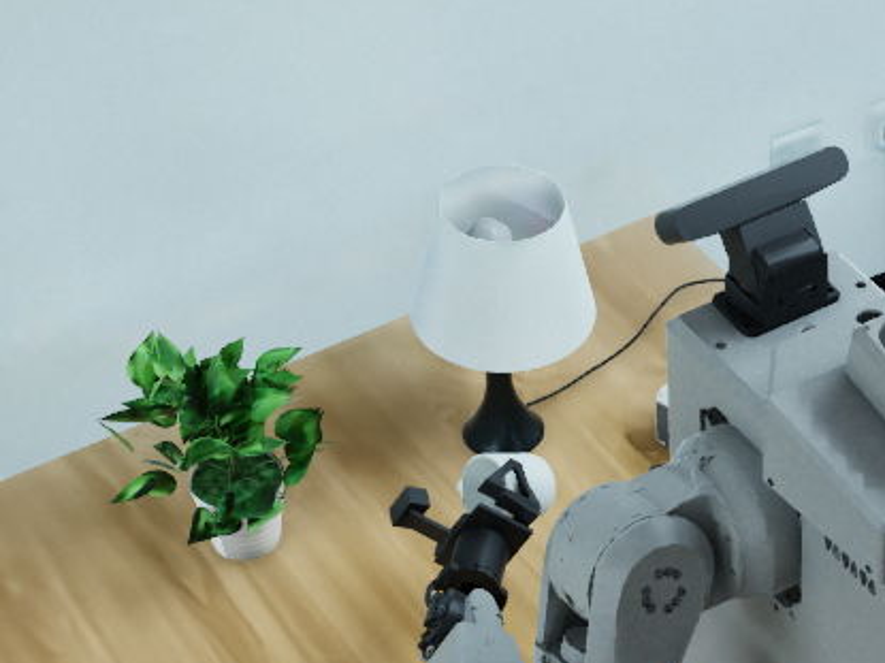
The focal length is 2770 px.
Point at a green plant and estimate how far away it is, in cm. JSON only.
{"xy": [246, 512], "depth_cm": 307.0}
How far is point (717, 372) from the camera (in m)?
2.362
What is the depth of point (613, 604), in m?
2.294
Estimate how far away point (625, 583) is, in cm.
228.9
